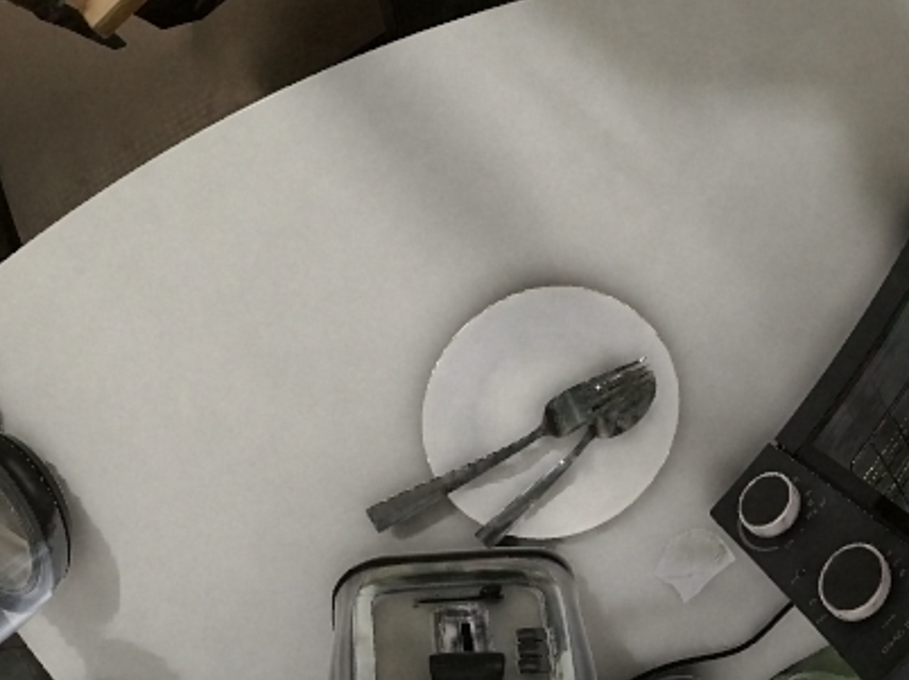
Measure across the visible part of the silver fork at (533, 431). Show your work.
Actual size ≈ 20.7 cm
Edge pixels: (375, 527), (648, 363)
Size in the image = sqrt((648 - 375)^2 + (527 - 363)^2) = 318 px
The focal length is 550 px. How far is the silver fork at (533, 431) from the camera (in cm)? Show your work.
Depth = focal length * actual size / size in the image = 550 * 20.7 / 318 = 35.8 cm
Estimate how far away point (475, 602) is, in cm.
32.4
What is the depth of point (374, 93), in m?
0.309
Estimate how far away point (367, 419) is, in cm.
35.7
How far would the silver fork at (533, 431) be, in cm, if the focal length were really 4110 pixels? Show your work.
Depth = focal length * actual size / size in the image = 4110 * 20.7 / 318 = 267.5 cm
